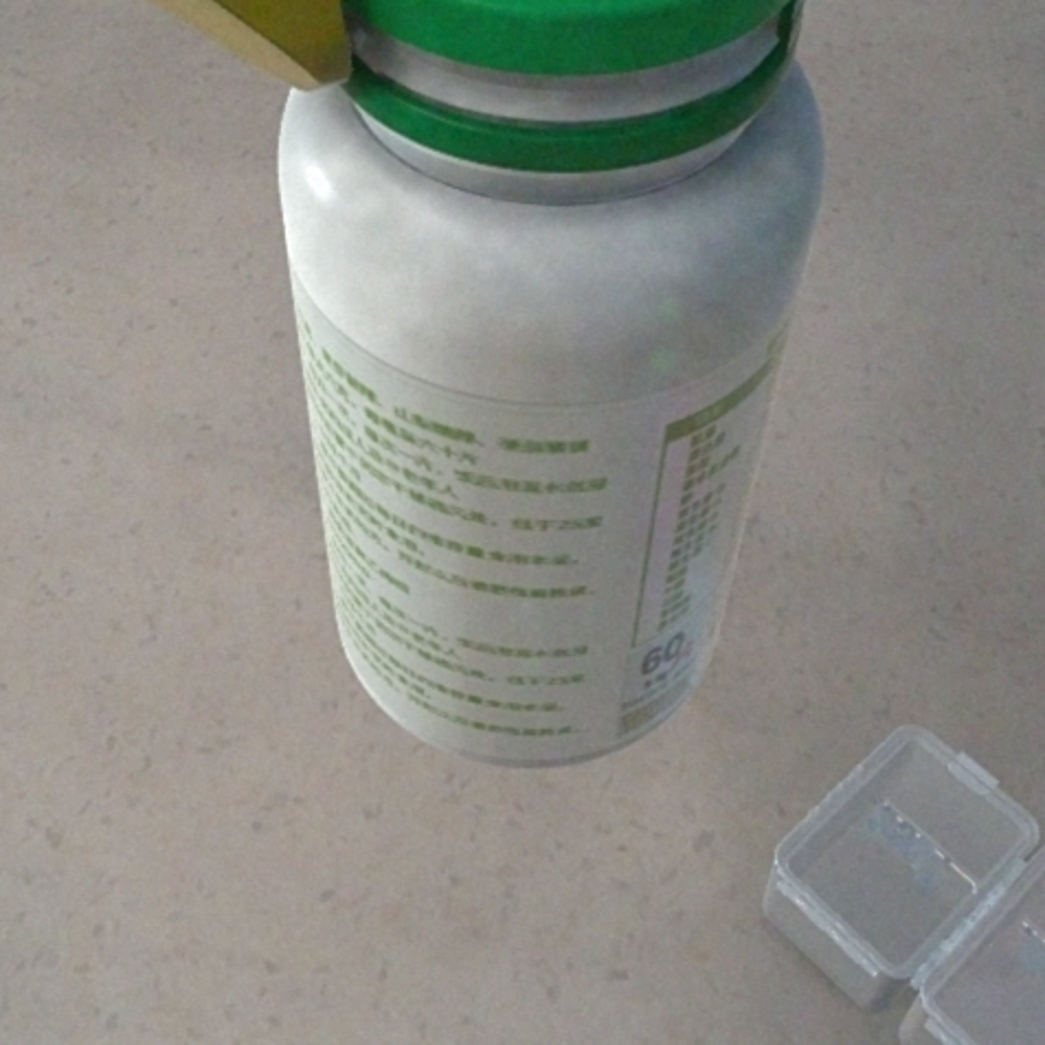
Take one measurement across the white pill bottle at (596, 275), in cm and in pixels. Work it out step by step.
True size ≈ 4.5 cm
Opposite edges: (289, 275), (805, 275)
Size in the image = 805 − 289 = 516 px
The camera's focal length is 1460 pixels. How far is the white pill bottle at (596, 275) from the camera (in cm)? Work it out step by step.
Depth = focal length × true size / size in the image = 1460 × 4.5 / 516 = 12.7 cm
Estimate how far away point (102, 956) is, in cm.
25.6
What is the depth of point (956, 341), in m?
0.34
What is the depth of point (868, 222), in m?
0.37
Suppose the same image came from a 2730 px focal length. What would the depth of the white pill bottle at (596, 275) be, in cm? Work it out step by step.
Depth = focal length × true size / size in the image = 2730 × 4.5 / 516 = 23.8 cm
